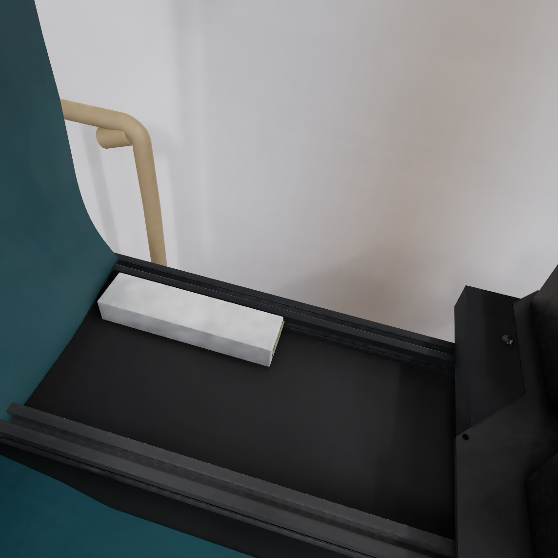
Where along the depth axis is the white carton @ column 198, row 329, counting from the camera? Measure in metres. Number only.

0.357

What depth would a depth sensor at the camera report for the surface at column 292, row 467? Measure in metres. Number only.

0.314

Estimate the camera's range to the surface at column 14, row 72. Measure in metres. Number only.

0.269

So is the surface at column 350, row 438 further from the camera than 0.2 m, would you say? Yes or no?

Yes.

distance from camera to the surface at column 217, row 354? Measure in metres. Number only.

0.371

